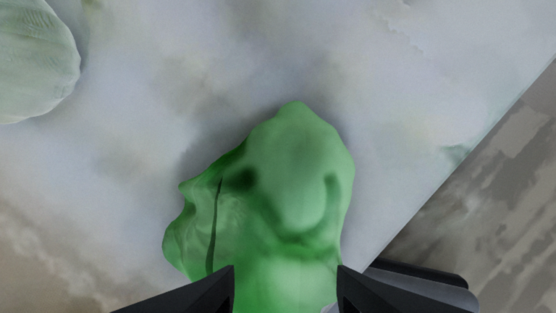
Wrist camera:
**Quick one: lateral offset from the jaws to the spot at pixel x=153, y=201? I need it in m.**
Centering the tool tip on the spot at pixel x=153, y=201 calls for a sideways translation of 0.097 m left.

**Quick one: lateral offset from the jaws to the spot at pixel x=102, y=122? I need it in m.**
Centering the tool tip on the spot at pixel x=102, y=122 calls for a sideways translation of 0.131 m left.

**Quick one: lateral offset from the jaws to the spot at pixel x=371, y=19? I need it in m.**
Centering the tool tip on the spot at pixel x=371, y=19 calls for a sideways translation of 0.063 m right.

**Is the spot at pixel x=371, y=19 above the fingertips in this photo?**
Yes.

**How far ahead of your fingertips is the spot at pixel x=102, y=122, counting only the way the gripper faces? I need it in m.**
In the gripper's forward direction, the gap from the tips to the spot at pixel x=102, y=122 measures 0.108 m.

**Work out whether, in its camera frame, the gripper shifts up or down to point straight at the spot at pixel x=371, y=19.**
To point right at the spot at pixel x=371, y=19, the image-frame shift for the gripper is up.

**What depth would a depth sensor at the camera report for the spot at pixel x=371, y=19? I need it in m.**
The distance from the camera to the spot at pixel x=371, y=19 is 0.236 m.

